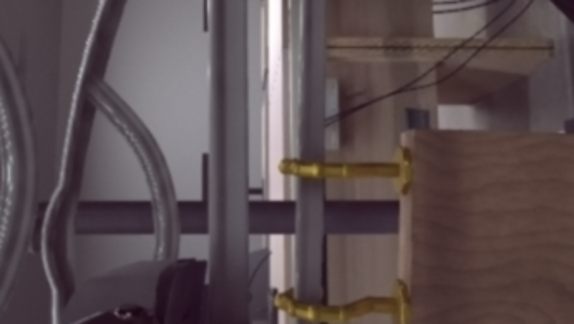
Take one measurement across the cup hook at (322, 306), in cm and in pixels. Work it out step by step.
Physical span: about 4.9 cm
Opposite edges: (275, 306), (409, 306)
Apparent span = 409 - 275 = 134 px
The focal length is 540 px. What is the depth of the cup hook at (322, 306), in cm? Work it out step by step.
Depth = focal length * physical span / apparent span = 540 * 4.9 / 134 = 19.7 cm
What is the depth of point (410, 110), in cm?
146.8
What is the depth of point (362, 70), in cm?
149.0
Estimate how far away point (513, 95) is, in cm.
169.6
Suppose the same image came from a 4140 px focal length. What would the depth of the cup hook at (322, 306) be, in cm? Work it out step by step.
Depth = focal length * physical span / apparent span = 4140 * 4.9 / 134 = 151.4 cm
